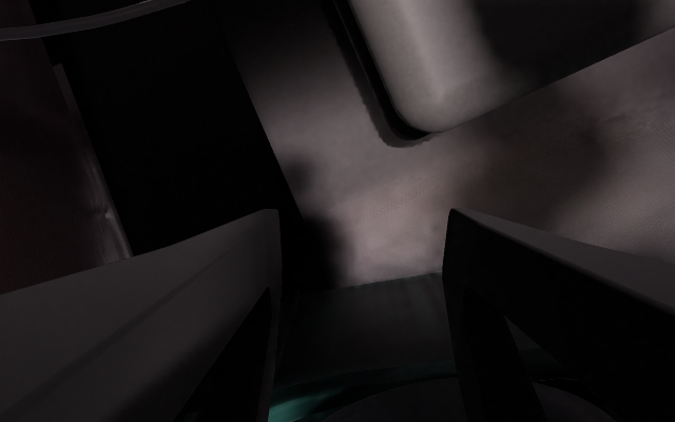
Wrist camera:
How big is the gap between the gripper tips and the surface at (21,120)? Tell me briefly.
roughly 442 mm
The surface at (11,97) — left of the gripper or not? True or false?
True.
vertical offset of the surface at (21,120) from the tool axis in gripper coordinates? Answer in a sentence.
You'd move 91 mm down.
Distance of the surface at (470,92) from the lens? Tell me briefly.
Estimated at 427 mm.
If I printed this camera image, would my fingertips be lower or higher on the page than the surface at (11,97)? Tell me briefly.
The fingertips are lower in the camera image.
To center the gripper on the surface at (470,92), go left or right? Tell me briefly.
Right, judging by the image.
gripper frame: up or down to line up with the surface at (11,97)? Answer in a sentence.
It's down.
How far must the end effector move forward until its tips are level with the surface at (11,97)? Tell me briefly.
Close to 337 mm.
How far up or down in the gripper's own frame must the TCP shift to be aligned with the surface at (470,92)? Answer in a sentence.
Shift 69 mm down.
